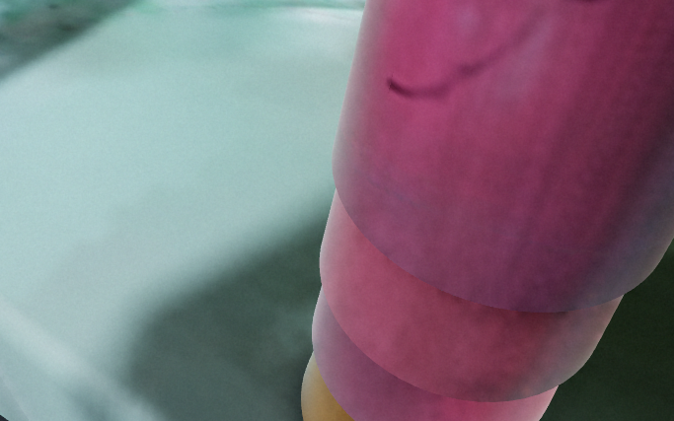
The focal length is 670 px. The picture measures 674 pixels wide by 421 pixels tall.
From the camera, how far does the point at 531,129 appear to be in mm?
103

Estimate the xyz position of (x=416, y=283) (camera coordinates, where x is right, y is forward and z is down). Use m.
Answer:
(0.016, 0.139, 0.015)

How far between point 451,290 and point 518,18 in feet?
0.186

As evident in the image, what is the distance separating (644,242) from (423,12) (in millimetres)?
59

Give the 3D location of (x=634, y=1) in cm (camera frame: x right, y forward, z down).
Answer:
(3.8, 8.7, -2.7)

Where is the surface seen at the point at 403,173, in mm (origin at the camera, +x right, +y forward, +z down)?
(12, 122, -7)

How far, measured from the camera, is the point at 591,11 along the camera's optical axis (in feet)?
0.291

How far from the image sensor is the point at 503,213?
115mm

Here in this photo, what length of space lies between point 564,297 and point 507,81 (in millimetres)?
49

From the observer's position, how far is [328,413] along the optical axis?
0.211 metres

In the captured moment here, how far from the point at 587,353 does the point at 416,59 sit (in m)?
0.092

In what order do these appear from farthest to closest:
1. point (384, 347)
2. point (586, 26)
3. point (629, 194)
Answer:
point (384, 347) > point (629, 194) > point (586, 26)

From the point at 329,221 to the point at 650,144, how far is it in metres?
0.085

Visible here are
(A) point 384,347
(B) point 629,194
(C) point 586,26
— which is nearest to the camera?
(C) point 586,26

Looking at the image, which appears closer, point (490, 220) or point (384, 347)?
point (490, 220)

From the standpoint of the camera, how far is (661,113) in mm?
99

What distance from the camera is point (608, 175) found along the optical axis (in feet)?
0.350

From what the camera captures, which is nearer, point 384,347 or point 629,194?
point 629,194

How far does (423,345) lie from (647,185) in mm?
61

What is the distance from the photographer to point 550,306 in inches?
5.10

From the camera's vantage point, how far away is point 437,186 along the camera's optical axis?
4.64 inches

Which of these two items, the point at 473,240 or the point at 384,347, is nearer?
the point at 473,240

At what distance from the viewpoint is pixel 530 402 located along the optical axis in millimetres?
173
